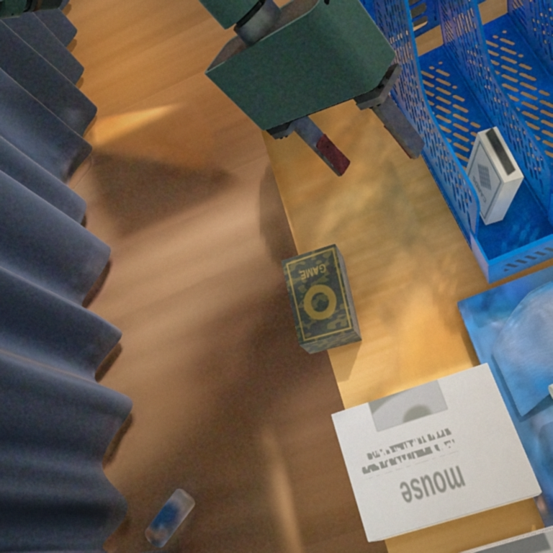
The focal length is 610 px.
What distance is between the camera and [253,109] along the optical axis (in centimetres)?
54.0

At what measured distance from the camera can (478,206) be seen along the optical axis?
21.95 inches

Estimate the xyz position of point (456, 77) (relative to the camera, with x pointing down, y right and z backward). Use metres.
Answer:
(-0.233, 0.210, -0.715)

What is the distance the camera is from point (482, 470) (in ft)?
1.639

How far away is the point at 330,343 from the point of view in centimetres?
63.2

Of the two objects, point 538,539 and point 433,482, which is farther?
point 433,482

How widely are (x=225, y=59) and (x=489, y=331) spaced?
34.9 centimetres

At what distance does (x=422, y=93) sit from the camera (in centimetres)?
59.3

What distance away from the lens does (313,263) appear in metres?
0.648

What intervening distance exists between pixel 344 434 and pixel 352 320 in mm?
118

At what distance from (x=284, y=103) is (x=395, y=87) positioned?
24.8cm

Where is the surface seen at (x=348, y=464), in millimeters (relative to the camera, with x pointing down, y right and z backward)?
(165, 63, -536)

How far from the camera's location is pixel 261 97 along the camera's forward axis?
52.0 cm

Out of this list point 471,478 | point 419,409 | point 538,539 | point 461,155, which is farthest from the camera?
point 461,155

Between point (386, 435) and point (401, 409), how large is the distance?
26mm

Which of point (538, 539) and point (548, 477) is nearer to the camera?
point (538, 539)

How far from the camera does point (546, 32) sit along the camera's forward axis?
0.634 meters

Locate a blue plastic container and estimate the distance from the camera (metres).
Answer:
(518, 238), 0.622 metres

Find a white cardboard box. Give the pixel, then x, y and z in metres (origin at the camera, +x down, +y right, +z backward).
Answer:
(435, 443), at (0.141, 0.135, -0.519)
